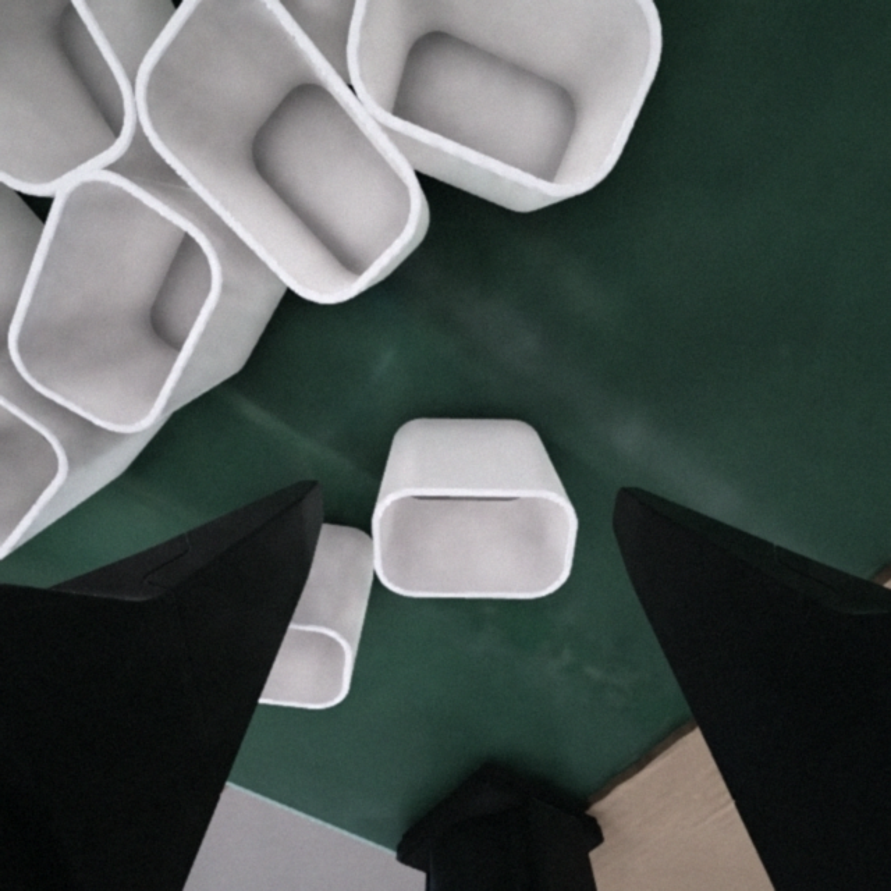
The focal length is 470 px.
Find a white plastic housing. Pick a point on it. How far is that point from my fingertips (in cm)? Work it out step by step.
Where the fingertips would meet: at (468, 505), depth ≈ 10.9 cm
White plastic housing: at (454, 507), depth ≈ 13.7 cm
Ahead = object depth − fingertip depth = 13.7 − 10.9 = 2.8 cm
Right of the fingertips ≈ -0.3 cm
Down from the fingertips ≈ 0.4 cm
Total distance = √(ahead² + right² + down²) = √(2.8² + (-0.3)² + 0.4²) = 2.8 cm
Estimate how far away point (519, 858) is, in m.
0.166
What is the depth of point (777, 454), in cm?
13.7
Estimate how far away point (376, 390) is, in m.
0.129
